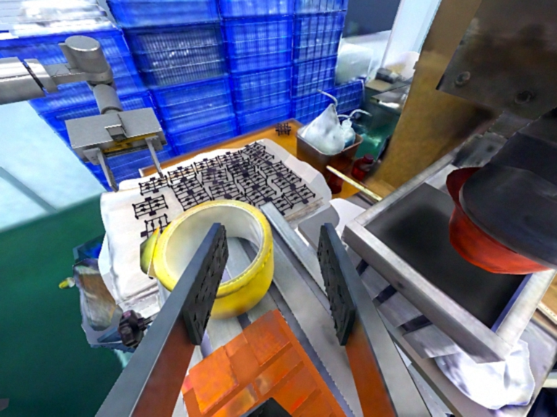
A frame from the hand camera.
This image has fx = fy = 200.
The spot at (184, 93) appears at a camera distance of 119.4 cm.
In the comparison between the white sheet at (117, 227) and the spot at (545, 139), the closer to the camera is the spot at (545, 139).
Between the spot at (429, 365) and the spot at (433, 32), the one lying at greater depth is the spot at (433, 32).
